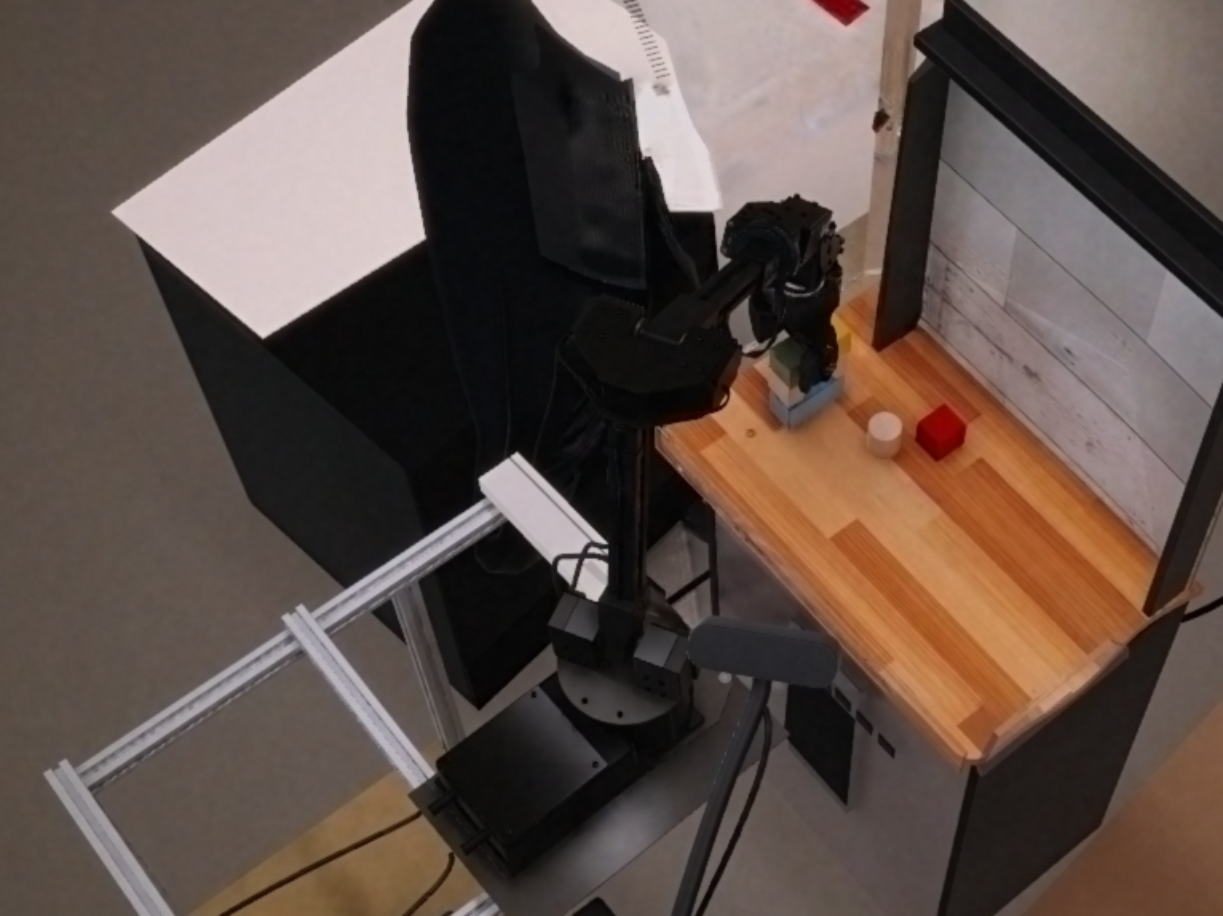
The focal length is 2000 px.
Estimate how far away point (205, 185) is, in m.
1.877
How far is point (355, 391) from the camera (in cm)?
176.6
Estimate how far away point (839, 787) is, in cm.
187.1
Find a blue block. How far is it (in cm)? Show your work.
Location: (799, 414)
Edge pixels: (771, 411), (839, 396)
Size in pixels = sqrt((839 - 771)^2 + (411 - 396)^2) = 70 px
Real size ≈ 6.1 cm
Depth = focal length * real size / size in pixels = 2000 * 6.1 / 70 = 174.3 cm
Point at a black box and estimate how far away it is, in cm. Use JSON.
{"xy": [332, 402], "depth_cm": 176.0}
